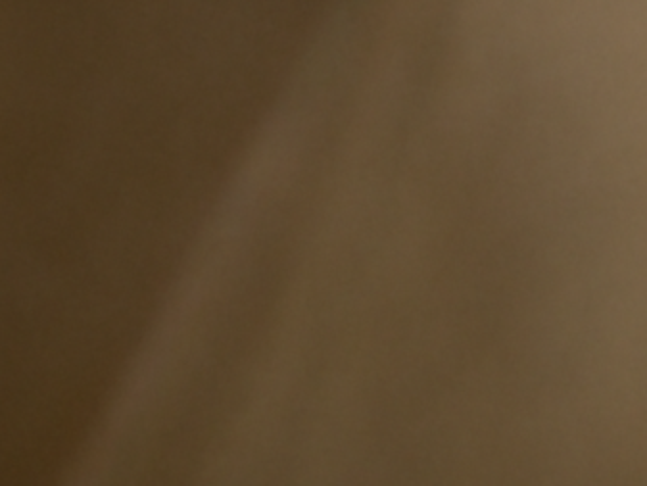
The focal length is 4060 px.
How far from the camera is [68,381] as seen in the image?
368 mm

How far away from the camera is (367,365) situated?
1.261ft

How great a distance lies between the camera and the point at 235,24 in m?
0.365

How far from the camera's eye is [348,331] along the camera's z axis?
38.2 centimetres

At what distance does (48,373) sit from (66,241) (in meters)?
0.013

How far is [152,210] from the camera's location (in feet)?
1.202

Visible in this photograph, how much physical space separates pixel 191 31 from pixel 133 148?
0.038 ft

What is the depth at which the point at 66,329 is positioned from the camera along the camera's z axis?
1.201 ft

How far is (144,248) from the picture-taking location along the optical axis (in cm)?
36.7

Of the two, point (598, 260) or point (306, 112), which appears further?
point (598, 260)

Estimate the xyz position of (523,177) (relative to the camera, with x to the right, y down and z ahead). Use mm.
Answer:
(19, -6, 389)

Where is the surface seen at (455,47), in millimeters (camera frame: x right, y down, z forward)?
(12, -18, 380)

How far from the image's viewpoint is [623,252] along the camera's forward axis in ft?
1.318

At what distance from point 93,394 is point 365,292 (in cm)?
2.9

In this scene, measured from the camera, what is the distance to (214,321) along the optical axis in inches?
14.70

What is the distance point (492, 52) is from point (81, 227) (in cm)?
4.5

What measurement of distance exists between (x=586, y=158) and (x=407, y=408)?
3.0cm

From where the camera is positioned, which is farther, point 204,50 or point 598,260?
point 598,260

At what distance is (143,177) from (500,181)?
4.0cm

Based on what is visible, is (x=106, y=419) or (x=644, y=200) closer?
(x=106, y=419)

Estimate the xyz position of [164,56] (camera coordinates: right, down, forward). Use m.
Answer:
(-0.014, -0.017, 0.362)
